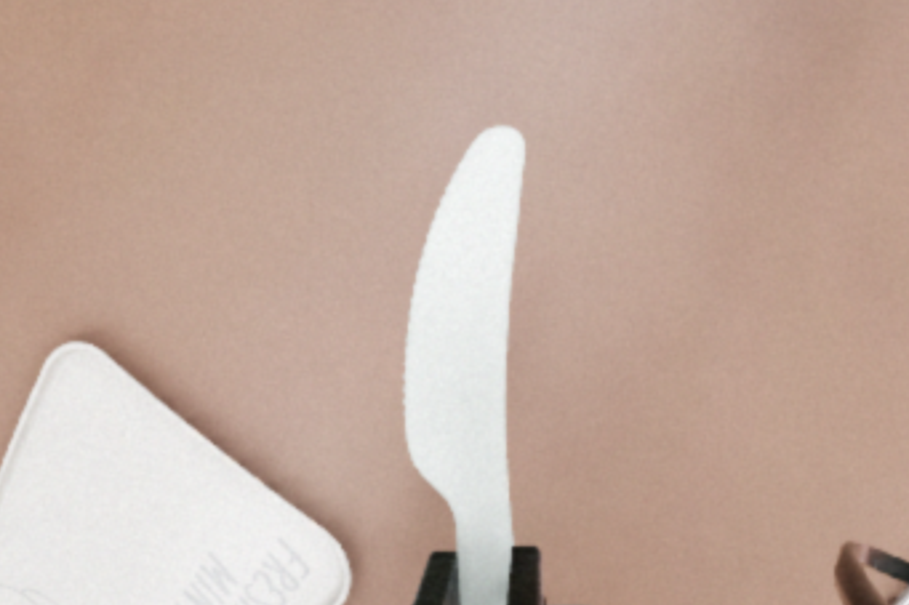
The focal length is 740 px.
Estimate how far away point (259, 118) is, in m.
0.349
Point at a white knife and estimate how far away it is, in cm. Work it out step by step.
Pixel: (454, 270)
Endpoints: (407, 445), (505, 448)
Size in pixels = √((505 - 407)² + (448 - 445)²) = 98 px
Actual size ≈ 2.1 cm
Depth = focal length × actual size / size in pixels = 740 × 2.1 / 98 = 15.9 cm
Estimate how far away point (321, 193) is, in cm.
35.6
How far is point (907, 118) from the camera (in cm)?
35.3
